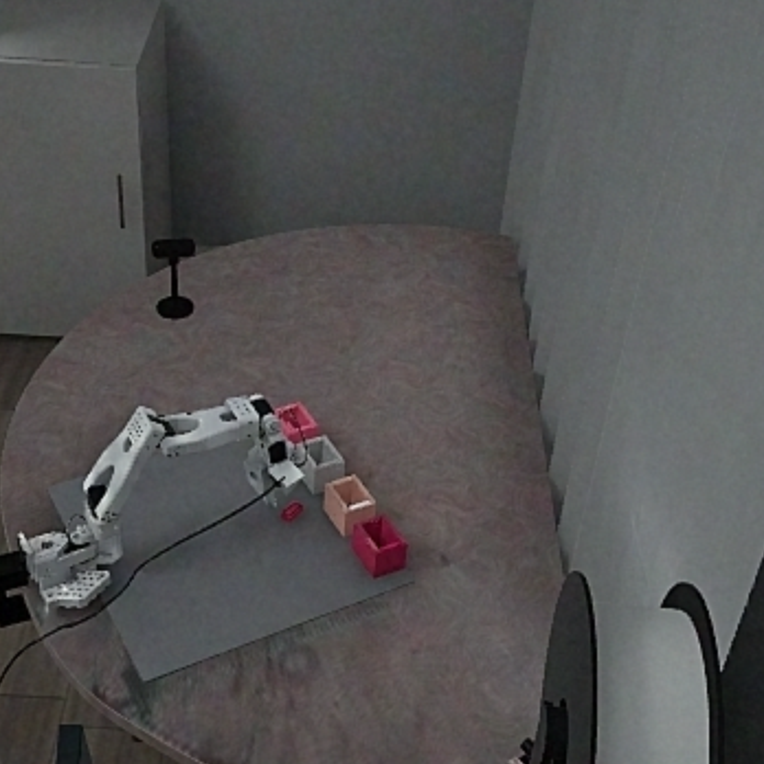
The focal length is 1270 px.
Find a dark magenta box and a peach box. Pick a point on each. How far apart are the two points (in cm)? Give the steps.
Dark magenta box: pixel (378, 530), depth ~ 172.6 cm
Peach box: pixel (352, 490), depth ~ 178.6 cm
Difference in the image plane ~ 6.0 cm
Depth difference = 178.6 - 172.6 = 6.0 cm
Distance = sqrt(difference in the image plane**2 + depth difference**2) = sqrt(6.0**2 + 6.0**2) = 8.5 cm
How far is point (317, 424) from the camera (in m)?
1.866
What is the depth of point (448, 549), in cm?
174.8
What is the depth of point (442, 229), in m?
2.422
